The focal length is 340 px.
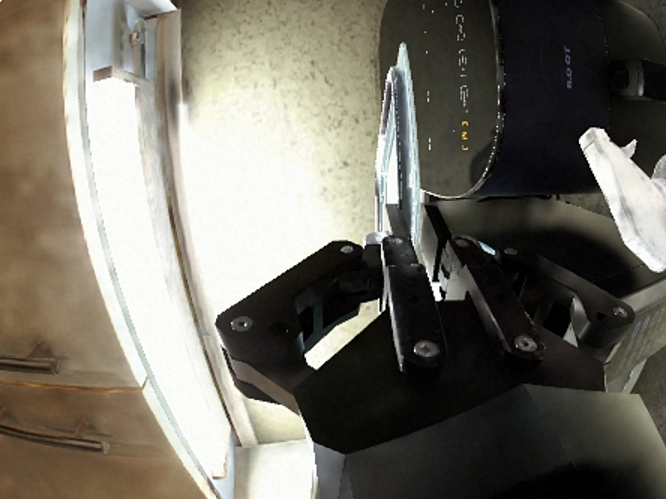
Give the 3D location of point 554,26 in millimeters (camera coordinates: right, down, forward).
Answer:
(177, -178, 186)

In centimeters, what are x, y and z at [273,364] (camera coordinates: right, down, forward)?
(-1.5, 2.9, 8.1)

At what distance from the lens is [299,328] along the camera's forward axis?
83 mm

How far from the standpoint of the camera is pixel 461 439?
3.7 centimetres

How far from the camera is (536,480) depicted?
2.7cm

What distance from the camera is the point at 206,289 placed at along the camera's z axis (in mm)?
518

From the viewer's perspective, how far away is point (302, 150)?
0.469 m

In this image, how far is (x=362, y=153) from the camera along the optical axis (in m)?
0.483

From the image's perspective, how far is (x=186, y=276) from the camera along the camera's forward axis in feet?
1.657

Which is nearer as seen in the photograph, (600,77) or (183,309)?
(600,77)

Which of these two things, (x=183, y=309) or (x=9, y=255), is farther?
(x=183, y=309)

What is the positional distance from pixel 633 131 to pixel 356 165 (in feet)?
1.227

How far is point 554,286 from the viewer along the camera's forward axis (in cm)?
9.7

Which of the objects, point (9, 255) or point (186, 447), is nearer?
point (9, 255)

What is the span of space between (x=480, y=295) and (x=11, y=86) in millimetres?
296

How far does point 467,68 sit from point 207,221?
403 mm

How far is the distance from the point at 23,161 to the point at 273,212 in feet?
1.178
